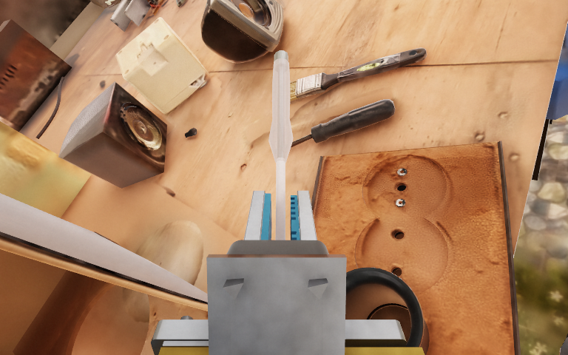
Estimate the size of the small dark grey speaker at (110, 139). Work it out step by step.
Physical span ≈ 13.1 cm
Edges: (79, 113), (154, 175)
Span in the image = sqrt((154 - 79)^2 + (175 - 113)^2) = 97 px
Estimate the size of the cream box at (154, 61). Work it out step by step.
Physical span ≈ 12.3 cm
Edges: (134, 38), (187, 98)
Span in the image = sqrt((187 - 134)^2 + (98 - 38)^2) = 80 px
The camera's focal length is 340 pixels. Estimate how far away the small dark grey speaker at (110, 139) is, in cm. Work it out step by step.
Depth = focal length * physical span / span in the image = 340 * 13.1 / 97 = 45.9 cm
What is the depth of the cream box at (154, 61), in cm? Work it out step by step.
Depth = focal length * physical span / span in the image = 340 * 12.3 / 80 = 52.3 cm
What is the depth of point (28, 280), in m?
0.371
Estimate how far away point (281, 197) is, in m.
0.172
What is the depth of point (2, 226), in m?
0.158
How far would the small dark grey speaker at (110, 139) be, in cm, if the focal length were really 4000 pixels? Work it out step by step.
Depth = focal length * physical span / span in the image = 4000 * 13.1 / 97 = 540.2 cm
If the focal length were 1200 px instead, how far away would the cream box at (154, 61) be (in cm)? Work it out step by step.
Depth = focal length * physical span / span in the image = 1200 * 12.3 / 80 = 184.5 cm
